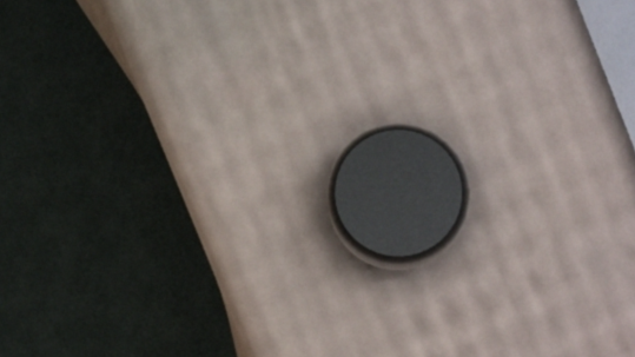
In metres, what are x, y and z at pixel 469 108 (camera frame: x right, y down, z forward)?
(0.039, -0.018, 0.858)

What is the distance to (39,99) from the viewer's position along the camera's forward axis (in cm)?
158.7

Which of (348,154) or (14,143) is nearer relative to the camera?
(348,154)

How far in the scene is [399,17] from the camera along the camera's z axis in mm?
861

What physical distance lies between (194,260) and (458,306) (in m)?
0.73

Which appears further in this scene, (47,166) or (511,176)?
(47,166)

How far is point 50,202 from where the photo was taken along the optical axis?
1.58 meters

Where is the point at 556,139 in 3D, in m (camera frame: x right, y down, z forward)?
(0.062, -0.010, 0.857)

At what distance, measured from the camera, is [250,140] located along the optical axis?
858 millimetres

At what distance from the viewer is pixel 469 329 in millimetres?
852

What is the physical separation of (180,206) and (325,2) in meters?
0.72

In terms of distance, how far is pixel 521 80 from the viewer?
859 mm

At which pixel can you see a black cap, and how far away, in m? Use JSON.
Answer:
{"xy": [377, 215], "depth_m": 0.832}

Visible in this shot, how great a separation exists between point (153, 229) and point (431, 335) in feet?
2.41

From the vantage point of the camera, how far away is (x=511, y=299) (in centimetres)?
85.2

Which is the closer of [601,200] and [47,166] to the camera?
[601,200]

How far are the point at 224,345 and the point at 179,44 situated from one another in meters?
0.72

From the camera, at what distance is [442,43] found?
0.86 m
